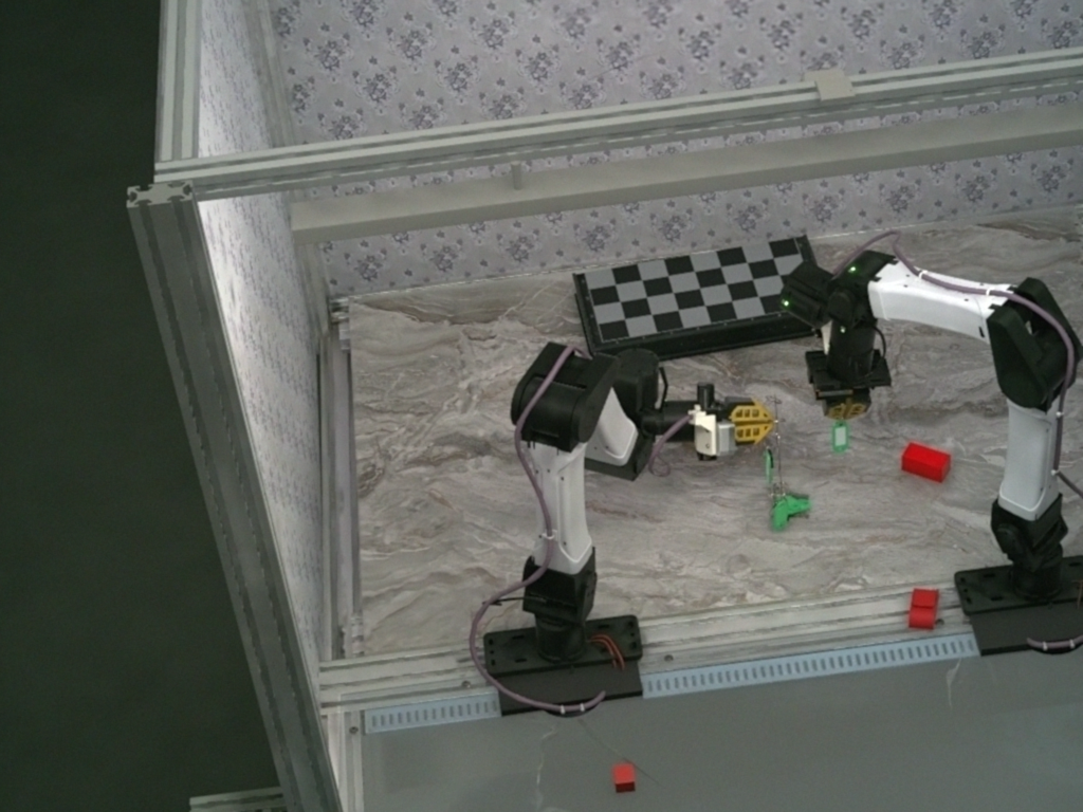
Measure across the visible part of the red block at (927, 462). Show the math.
True size ≈ 6.8 cm
Edge pixels: (902, 454), (950, 470)
Apparent size = √((950 − 902)² + (470 − 454)²) = 51 px
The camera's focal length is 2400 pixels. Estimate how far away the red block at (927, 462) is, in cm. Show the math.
Depth = focal length × true size / apparent size = 2400 × 6.8 / 51 = 320.0 cm
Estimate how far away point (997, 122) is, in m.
2.264
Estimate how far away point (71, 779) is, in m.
3.999
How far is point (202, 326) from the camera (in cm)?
230.8
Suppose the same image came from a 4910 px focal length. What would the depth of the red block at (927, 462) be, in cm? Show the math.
Depth = focal length × true size / apparent size = 4910 × 6.8 / 51 = 654.7 cm
